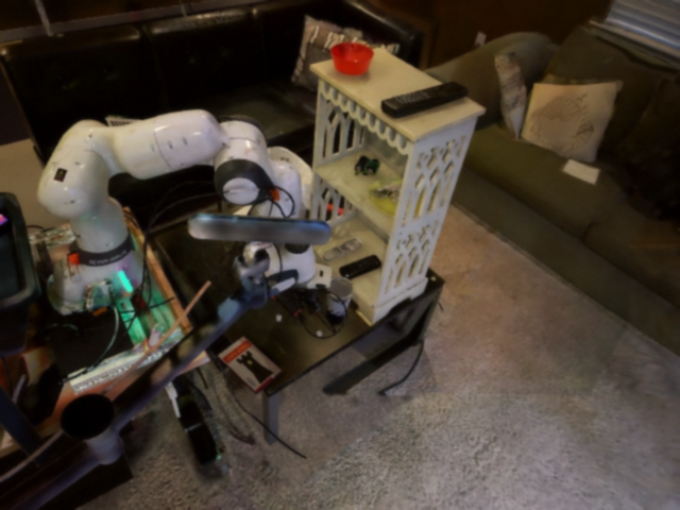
> What's the depth of the red plastic bowl at [359, 55] in this frame (cm)? Use a full sentence.
The distance between the lens and the red plastic bowl at [359, 55] is 134 centimeters.
> What's the depth of the surface at [492, 44] in this frame (cm)? Use a full sentence.
The distance between the lens and the surface at [492, 44] is 266 centimeters.
> What's the depth of the surface at [179, 194] in this frame (cm)? Use a full sentence.
The distance between the lens and the surface at [179, 194] is 221 centimeters.
> What's the depth of the green toy vehicle at [363, 165] in this frame (cm)? Use a full sentence.
The distance between the lens and the green toy vehicle at [363, 165] is 152 centimeters.
> What's the depth of the black remote at [446, 91] in this frame (cm)? Use a full sentence.
The distance between the lens and the black remote at [446, 91] is 122 centimeters.
> What's the depth of the tower quest box at [249, 373] in this frame (cm)? Use a full sentence.
The distance between the lens and the tower quest box at [249, 373] is 144 centimeters.
> What distance is the yellow-green plate at [389, 208] from the camera at (cm)? Use a full sentence.
The camera is separated from the yellow-green plate at [389, 208] by 144 centimeters.
> Straight-line distance, the red plastic bowl at [359, 55] to the tower quest box at [249, 373] (cm)? Use a full sentence.
The distance from the red plastic bowl at [359, 55] to the tower quest box at [249, 373] is 98 centimeters.
